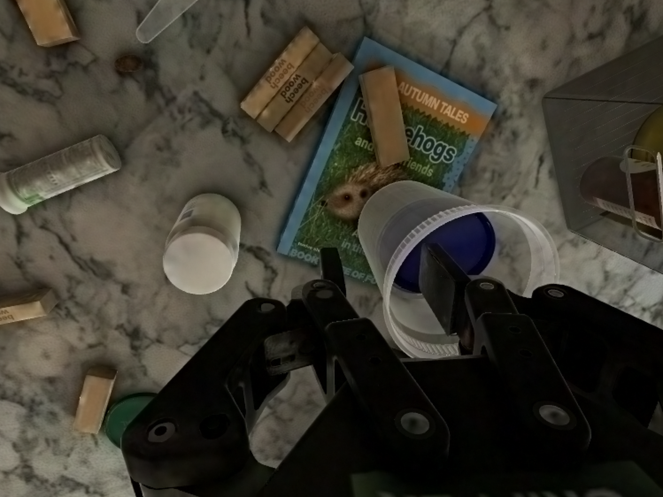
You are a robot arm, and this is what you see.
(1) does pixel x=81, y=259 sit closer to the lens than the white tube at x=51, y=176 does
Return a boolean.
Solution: False
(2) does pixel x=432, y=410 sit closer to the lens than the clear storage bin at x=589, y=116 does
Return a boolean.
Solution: True
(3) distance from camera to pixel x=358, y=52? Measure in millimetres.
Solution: About 320mm.
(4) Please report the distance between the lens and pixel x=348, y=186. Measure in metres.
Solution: The depth is 0.360m.
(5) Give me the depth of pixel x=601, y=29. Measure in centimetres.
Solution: It's 35.7cm away.
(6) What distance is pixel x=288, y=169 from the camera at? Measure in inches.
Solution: Looks like 13.9in.
